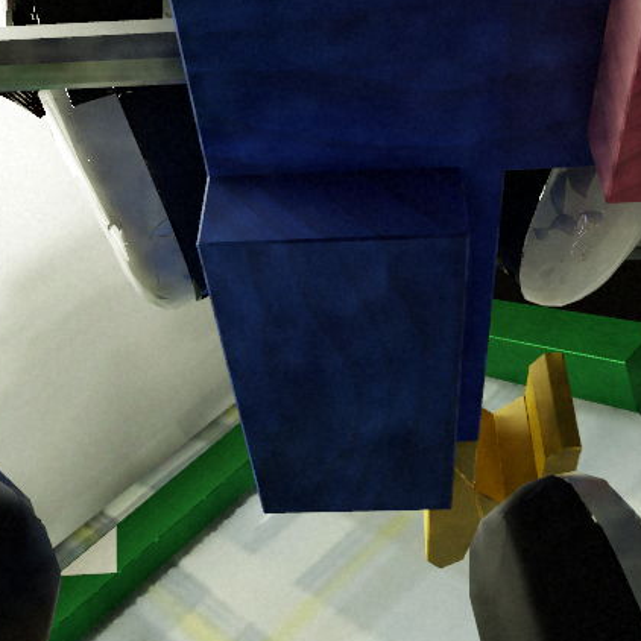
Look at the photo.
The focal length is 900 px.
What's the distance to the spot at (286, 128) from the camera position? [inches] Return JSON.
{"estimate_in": 3.5}

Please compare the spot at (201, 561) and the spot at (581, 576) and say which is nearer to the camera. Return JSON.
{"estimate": "spot at (581, 576)"}

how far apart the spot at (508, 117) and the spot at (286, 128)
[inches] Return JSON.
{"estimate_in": 0.8}

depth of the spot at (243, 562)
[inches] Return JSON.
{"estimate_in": 13.7}

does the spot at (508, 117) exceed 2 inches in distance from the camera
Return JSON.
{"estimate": true}

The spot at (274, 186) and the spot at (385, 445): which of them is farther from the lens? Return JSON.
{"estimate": "spot at (385, 445)"}

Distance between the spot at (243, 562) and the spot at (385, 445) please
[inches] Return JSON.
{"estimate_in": 9.9}

